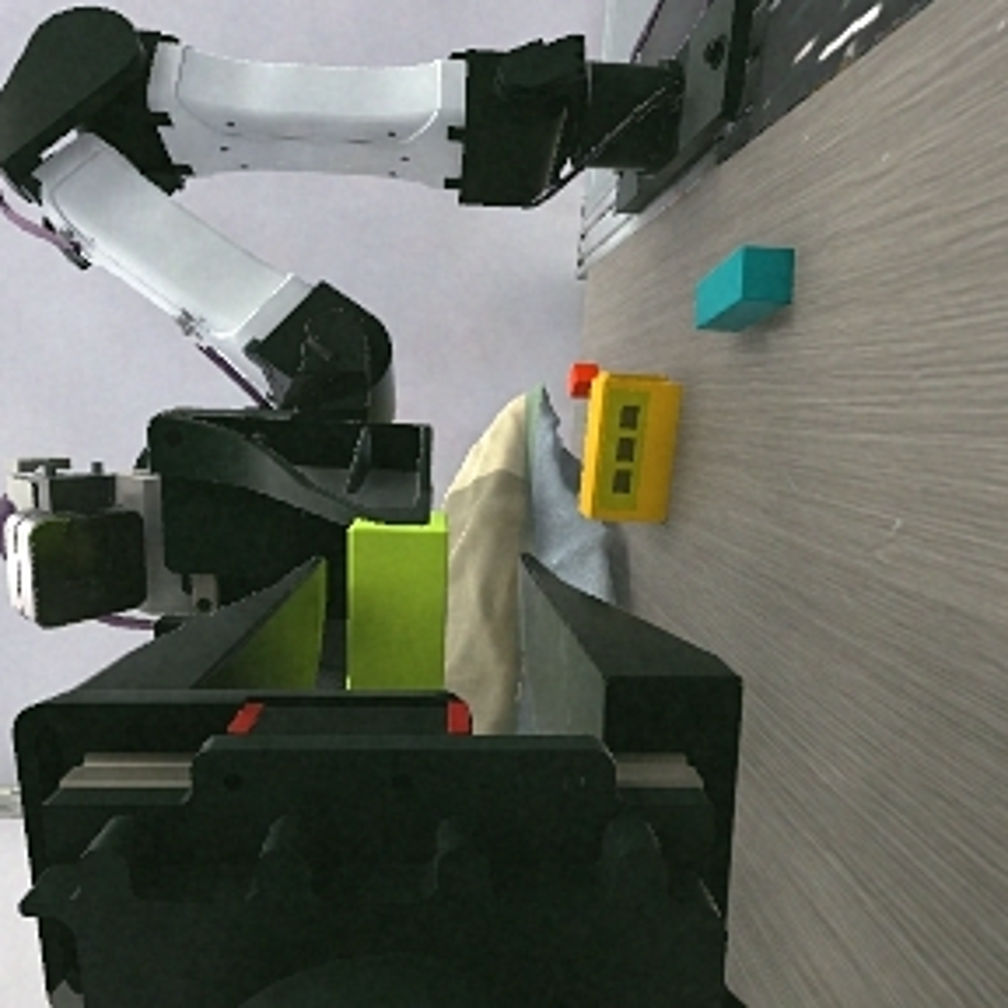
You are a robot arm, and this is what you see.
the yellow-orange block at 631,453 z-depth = 42.0 centimetres
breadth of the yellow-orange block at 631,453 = 6.0 centimetres
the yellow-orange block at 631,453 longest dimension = 9.9 centimetres
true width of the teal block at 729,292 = 5.1 centimetres
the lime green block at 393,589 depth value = 15.1 centimetres
